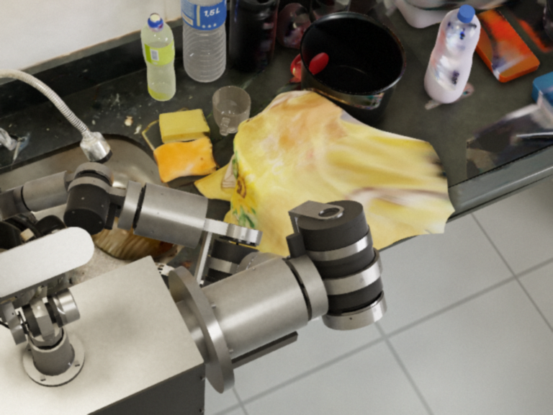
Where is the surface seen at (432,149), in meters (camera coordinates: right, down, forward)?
(0.314, -0.117, 1.978)

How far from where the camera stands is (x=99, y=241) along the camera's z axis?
2038mm

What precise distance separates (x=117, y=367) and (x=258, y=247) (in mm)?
717

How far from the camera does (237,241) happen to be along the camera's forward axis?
5.230 ft

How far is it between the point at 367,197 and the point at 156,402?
29.99 inches

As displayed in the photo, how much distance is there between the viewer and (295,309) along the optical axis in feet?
4.225

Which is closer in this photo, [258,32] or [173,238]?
[173,238]

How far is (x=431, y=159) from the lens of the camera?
1968mm

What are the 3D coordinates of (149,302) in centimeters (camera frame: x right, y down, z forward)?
(-15.6, 11.7, 120.6)

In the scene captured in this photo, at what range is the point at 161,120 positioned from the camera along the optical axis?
6.516ft

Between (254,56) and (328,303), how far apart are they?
0.862m

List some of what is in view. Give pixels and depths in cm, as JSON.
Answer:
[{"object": "yellow rectangular block", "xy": [194, 126], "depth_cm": 199.0}, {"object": "small yellow-green bottle", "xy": [163, 47], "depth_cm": 189.7}, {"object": "black round container", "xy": [363, 63], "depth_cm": 210.8}, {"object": "orange sponge", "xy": [173, 162], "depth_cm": 194.8}, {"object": "small clear cup", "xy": [230, 97], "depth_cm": 201.6}, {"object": "blue label water bottle", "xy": [207, 47], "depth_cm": 198.0}]

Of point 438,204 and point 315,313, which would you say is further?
point 438,204

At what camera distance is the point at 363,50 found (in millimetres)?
2081

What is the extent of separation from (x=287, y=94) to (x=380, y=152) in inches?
8.77

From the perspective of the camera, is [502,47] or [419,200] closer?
[419,200]

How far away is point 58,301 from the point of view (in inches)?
41.32

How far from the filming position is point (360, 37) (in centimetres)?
205.8
